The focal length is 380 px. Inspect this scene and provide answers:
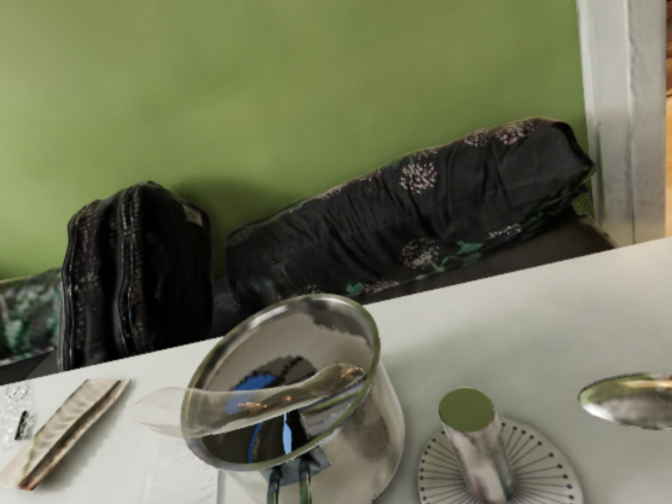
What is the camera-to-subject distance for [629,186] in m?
0.917

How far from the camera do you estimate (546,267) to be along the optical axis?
0.445 meters

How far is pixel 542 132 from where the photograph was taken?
743 millimetres

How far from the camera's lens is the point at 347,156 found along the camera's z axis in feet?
3.259

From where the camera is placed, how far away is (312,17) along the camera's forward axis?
0.841 metres

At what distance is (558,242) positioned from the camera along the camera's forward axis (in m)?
0.801

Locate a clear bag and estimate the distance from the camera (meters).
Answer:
(19,421), 0.549 meters

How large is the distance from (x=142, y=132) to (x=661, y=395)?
1154mm

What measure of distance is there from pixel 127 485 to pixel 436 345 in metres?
0.362

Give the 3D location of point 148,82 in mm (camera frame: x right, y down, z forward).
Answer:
(-489, -439, 950)

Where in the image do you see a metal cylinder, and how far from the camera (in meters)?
(473,453), 0.235 meters

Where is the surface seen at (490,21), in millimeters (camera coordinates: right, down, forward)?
(314, -476, 815)

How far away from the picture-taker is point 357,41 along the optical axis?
0.857 m

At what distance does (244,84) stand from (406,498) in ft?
3.014

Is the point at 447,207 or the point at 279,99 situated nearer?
the point at 447,207

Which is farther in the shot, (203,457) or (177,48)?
(177,48)

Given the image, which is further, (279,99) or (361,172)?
(361,172)

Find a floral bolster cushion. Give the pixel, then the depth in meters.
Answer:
[302, 254], 0.893 meters

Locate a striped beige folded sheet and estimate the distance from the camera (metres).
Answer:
[92,390], 0.541 metres

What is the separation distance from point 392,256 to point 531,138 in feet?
1.168

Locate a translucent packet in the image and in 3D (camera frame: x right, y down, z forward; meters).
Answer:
(256, 407), at (-0.061, 0.119, 0.287)

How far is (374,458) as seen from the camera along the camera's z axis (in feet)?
0.917
